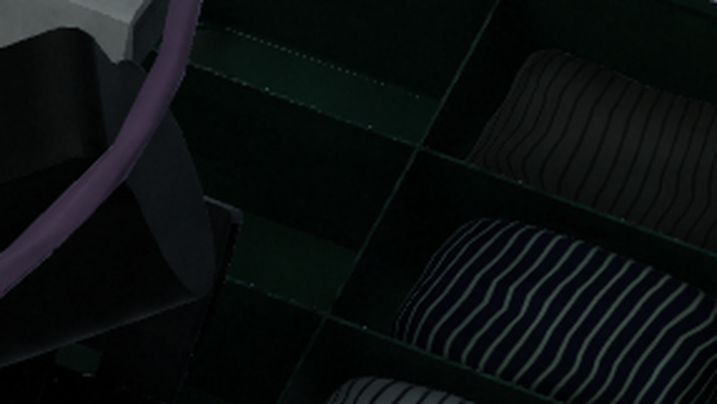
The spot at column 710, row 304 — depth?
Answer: 4.7 feet.
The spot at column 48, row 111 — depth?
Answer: 3.8 feet.
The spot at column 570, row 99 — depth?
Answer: 4.8 feet.
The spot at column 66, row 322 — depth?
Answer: 3.9 feet.
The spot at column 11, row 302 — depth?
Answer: 3.9 feet.
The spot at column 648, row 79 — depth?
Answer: 4.9 feet.
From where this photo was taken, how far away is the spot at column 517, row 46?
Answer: 5.0 feet.
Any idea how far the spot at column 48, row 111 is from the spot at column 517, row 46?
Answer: 1.2 feet.
